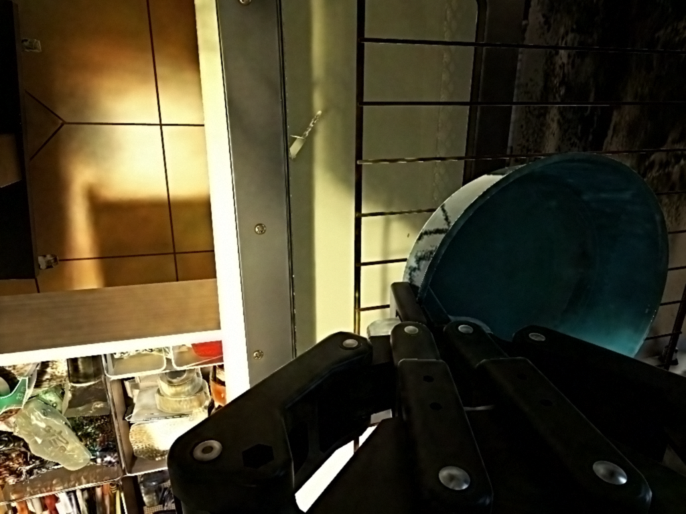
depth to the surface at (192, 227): 123.9 cm
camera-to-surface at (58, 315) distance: 46.7 cm
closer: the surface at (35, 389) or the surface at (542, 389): the surface at (542, 389)
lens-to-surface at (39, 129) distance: 106.1 cm
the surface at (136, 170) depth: 115.1 cm
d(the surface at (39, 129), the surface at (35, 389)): 83.7 cm
